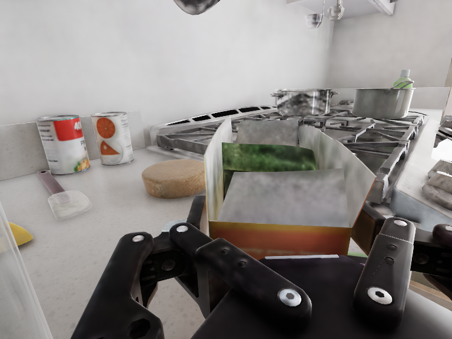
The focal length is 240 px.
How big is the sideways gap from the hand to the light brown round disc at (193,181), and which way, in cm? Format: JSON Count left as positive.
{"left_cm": 8}
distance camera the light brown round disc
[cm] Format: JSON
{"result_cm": 38}
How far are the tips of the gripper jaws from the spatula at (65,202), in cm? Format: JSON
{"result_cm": 33}
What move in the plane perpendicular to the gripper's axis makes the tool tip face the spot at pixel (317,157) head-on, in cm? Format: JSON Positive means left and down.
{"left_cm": -4, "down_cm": -3}
